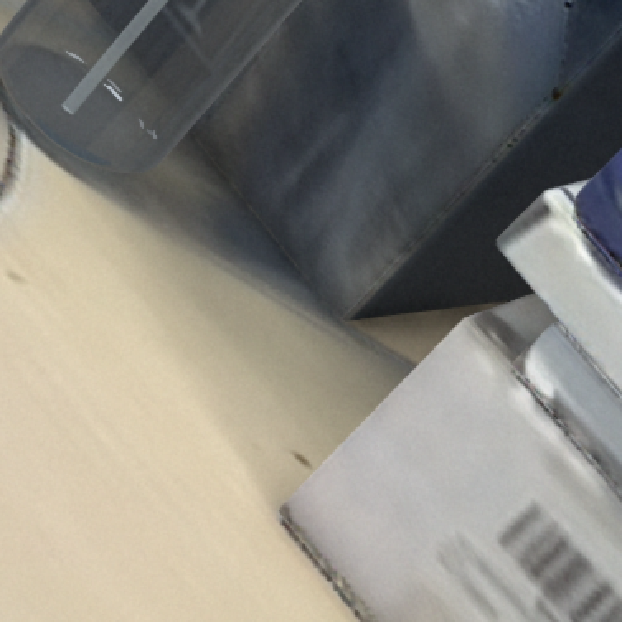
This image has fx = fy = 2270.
Query: Distance, the spot at pixel (467, 436) to the spot at pixel (337, 469) (cm)?
Result: 2.5 cm
Query: Tell me how far into the scene the spot at pixel (474, 150) sits, measured from the camera. In cm, please.
Result: 44.0 cm
Query: I'd like to know which is nearer the camera: the spot at pixel (467, 436) or the spot at pixel (322, 108).
Result: the spot at pixel (467, 436)
Query: Estimate the distance between the camera and the spot at pixel (337, 469). In cm, please.
Result: 38.5 cm
Query: Between the spot at pixel (538, 330) and the spot at pixel (495, 174), which is nearer the lens?
Result: the spot at pixel (538, 330)
Query: The spot at pixel (261, 126) to the spot at pixel (495, 174), how far (cm)?
Result: 5.2 cm
Query: What's the distance to the spot at pixel (261, 126) from the camera position (cm)?
Result: 46.5 cm
